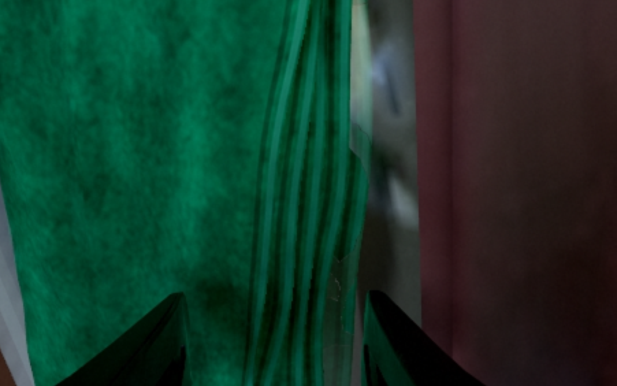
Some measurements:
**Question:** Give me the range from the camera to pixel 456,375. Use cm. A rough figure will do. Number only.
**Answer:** 6

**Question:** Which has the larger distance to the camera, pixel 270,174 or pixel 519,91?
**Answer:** pixel 270,174

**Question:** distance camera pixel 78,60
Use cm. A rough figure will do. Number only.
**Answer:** 9

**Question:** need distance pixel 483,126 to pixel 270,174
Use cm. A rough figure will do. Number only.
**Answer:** 5

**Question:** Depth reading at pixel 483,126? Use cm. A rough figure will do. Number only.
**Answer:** 8

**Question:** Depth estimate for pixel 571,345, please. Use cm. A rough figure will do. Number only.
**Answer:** 7

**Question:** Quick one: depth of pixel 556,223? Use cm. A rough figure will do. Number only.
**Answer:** 7

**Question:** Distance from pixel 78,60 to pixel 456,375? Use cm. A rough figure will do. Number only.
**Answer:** 10

